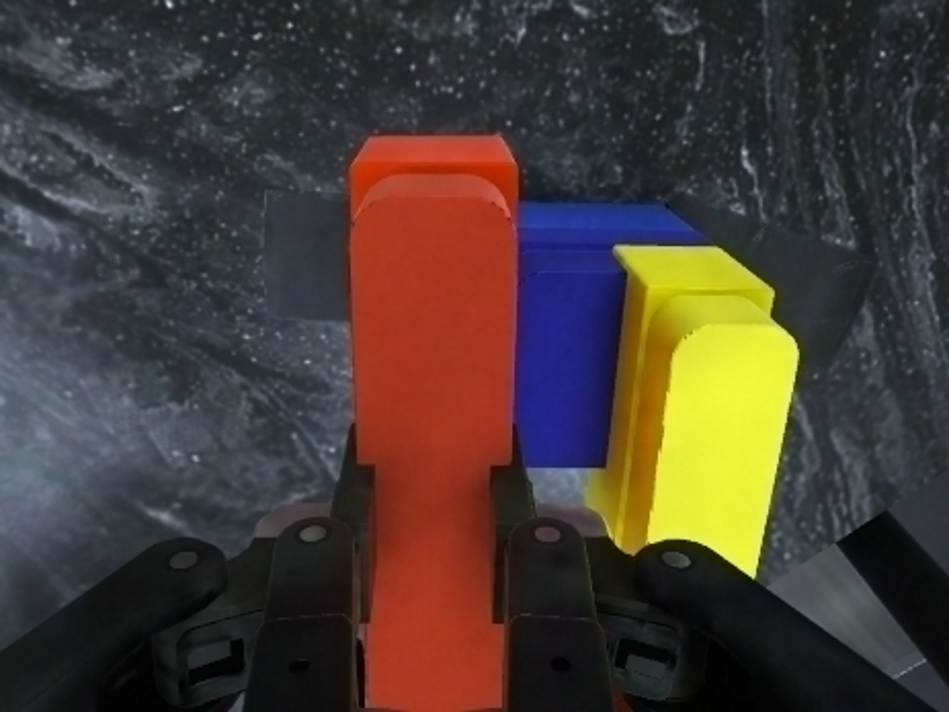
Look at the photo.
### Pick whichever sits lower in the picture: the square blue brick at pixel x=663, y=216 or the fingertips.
the fingertips

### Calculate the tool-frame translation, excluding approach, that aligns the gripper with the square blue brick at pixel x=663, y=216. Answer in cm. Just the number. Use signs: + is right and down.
[7.5, -2.8]

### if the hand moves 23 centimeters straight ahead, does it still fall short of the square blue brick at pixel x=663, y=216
no

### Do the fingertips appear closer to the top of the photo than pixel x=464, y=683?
yes

